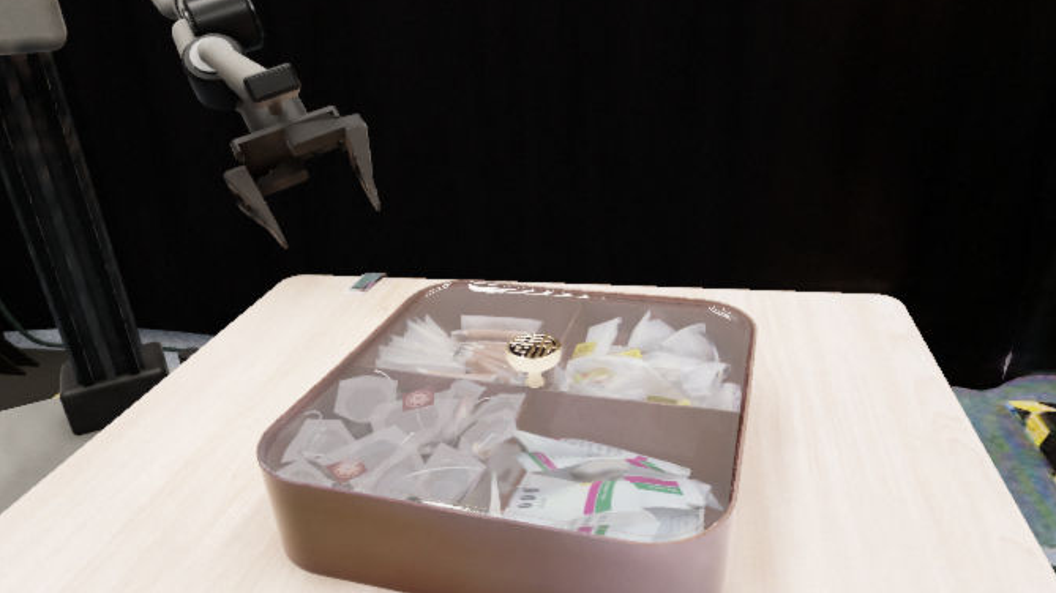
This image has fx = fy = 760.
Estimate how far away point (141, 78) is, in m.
1.815
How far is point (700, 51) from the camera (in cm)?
166.9
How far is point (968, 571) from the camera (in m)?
0.396
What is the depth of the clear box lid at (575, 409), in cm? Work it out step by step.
True size ≈ 25.0 cm
Endpoints: (326, 378), (736, 430)
Size in pixels = √((736 − 326)² + (430 − 378)²) = 413 px
Distance = focal length × true size ÷ size in pixels = 760 × 25.0 ÷ 413 = 46.0 cm
